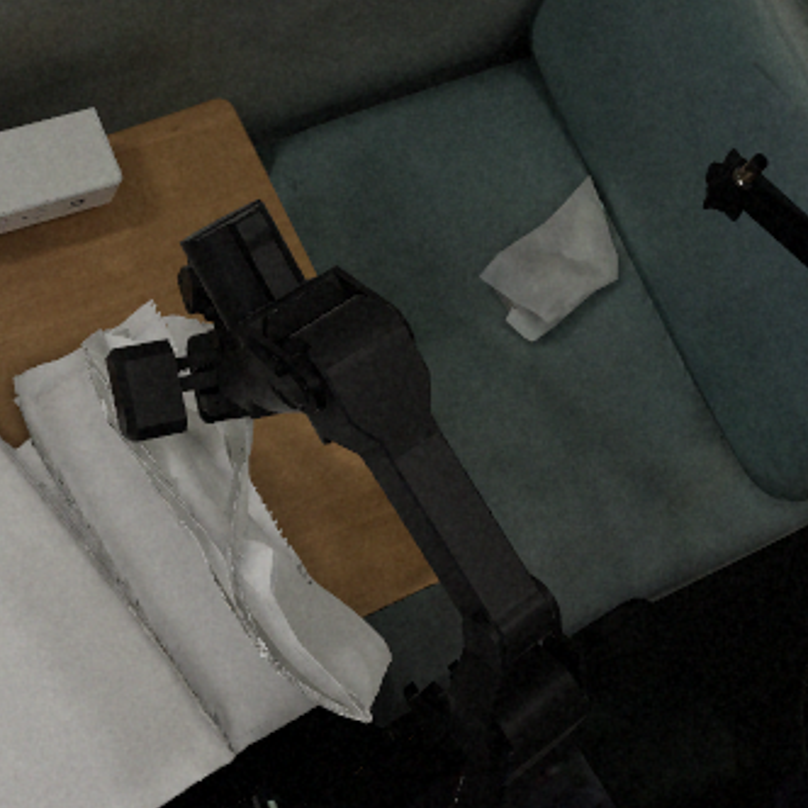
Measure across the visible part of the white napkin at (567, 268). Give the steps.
True size: about 9.2 cm
Edge pixels: (533, 230), (589, 294)
Size in pixels = sqrt((589 - 533)^2 + (294 - 230)^2) = 85 px
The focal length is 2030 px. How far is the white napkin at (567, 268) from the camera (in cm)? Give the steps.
Distance = focal length * true size / size in pixels = 2030 * 9.2 / 85 = 219.7 cm
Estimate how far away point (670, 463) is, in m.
2.194
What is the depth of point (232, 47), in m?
1.972
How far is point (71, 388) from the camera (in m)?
1.647
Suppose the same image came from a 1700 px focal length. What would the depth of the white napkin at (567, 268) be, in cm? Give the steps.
Distance = focal length * true size / size in pixels = 1700 * 9.2 / 85 = 184.0 cm
